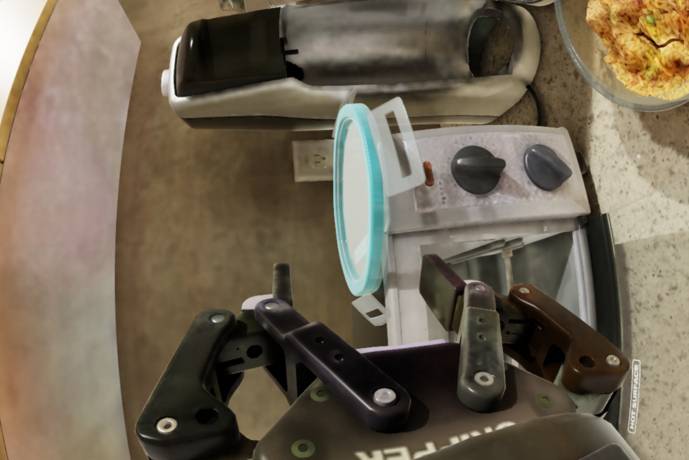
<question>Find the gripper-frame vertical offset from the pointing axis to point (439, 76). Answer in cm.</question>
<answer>Up: 13.5 centimeters.</answer>
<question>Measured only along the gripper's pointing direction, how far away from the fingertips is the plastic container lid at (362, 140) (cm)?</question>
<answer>8.1 centimeters.</answer>
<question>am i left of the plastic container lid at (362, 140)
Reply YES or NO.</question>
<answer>YES.</answer>
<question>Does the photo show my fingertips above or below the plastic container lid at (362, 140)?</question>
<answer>Below.</answer>
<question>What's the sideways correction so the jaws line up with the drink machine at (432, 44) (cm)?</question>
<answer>Right: 15.4 centimeters.</answer>
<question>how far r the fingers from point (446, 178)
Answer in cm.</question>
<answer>11.9 centimeters.</answer>
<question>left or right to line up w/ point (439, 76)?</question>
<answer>Right.</answer>
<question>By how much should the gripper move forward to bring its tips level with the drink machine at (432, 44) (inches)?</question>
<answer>10.8 inches.</answer>
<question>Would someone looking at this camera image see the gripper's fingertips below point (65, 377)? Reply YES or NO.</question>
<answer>NO.</answer>
